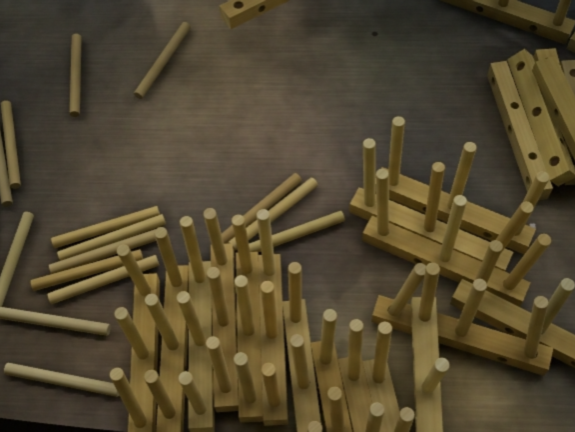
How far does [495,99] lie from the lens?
30.24 inches

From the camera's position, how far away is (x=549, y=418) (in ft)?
2.06

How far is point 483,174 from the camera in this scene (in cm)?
73.2

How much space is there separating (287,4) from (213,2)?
75 millimetres

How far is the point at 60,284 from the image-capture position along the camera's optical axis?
69.3cm

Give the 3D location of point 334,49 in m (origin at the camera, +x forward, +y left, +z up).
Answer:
(0.803, -0.045, 0.158)

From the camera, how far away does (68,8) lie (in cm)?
84.0

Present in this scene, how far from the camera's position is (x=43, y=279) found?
0.69 m

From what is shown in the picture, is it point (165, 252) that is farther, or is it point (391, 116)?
point (391, 116)

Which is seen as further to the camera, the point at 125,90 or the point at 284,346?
the point at 125,90

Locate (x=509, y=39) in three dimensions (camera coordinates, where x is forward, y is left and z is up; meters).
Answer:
(0.802, -0.209, 0.166)

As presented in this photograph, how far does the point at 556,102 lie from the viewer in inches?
28.36

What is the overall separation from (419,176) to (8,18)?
0.44m

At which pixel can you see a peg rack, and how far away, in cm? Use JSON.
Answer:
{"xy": [428, 361], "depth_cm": 62.6}

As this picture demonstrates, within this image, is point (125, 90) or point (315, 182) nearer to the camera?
point (315, 182)

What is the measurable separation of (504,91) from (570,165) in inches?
3.64

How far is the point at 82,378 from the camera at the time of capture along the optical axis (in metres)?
0.65

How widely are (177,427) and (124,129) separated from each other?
28.6cm
